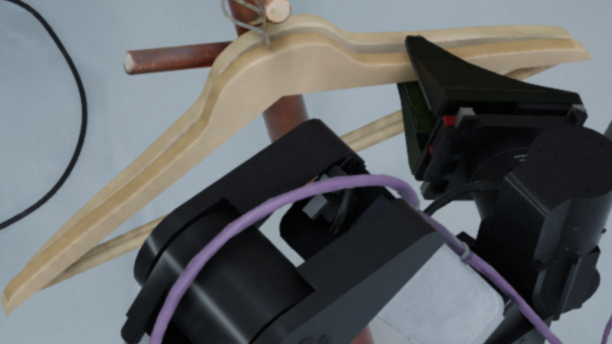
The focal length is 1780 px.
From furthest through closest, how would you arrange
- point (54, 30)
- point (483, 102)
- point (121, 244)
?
point (54, 30)
point (121, 244)
point (483, 102)

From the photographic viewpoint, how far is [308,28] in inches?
46.28

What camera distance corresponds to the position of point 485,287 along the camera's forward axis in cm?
101.6

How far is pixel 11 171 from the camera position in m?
2.15

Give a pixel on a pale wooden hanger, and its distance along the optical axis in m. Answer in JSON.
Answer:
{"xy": [239, 99], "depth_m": 1.151}

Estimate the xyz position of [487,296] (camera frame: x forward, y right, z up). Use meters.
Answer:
(1.016, 0.103, -0.071)

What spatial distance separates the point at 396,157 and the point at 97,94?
1.258 ft

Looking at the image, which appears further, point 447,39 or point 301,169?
point 447,39

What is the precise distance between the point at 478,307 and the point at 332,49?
0.22 m

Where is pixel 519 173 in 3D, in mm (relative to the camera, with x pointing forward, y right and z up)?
(1038, 124, -1)

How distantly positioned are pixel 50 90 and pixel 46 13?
0.383 ft

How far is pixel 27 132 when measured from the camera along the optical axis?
217.2 cm

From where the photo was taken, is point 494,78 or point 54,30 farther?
point 54,30

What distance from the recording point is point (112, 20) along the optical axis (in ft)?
7.33

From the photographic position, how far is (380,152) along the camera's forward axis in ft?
6.86

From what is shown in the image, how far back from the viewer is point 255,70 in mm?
1135

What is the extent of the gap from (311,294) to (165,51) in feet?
1.25

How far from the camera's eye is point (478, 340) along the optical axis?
1.03 m

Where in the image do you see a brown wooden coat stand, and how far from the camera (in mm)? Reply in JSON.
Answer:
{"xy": [200, 60], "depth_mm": 1190}
